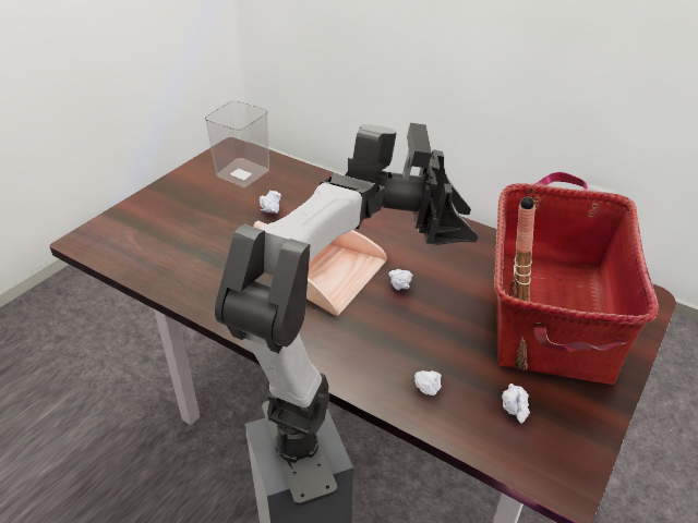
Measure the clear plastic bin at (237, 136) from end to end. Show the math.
Real span ≈ 22.1 cm
Endpoints: (235, 100), (240, 187)
Apparent span = √((240 - 235)² + (187 - 100)²) = 87 px
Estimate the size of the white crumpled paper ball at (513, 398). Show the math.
Real span ≈ 4.9 cm
Endpoints: (504, 391), (528, 410)
Apparent span = √((528 - 504)² + (410 - 391)²) = 31 px
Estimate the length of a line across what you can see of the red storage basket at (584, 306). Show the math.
Real span ≈ 26.2 cm
Endpoints: (495, 274), (650, 281)
Apparent span = √((650 - 495)² + (281 - 274)²) = 155 px
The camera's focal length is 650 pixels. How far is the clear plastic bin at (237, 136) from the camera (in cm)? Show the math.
Distance from the camera = focal length × real span / apparent span = 650 × 22.1 / 87 = 165.1 cm
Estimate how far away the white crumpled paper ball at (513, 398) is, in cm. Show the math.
Distance from the camera = focal length × real span / apparent span = 650 × 4.9 / 31 = 102.7 cm
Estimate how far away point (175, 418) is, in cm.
194.8
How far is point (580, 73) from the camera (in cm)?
206.9
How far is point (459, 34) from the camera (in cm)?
223.0
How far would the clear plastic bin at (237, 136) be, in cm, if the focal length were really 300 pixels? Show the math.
Distance from the camera = focal length × real span / apparent span = 300 × 22.1 / 87 = 76.2 cm
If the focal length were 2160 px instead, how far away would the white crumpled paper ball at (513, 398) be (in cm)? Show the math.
Distance from the camera = focal length × real span / apparent span = 2160 × 4.9 / 31 = 341.4 cm
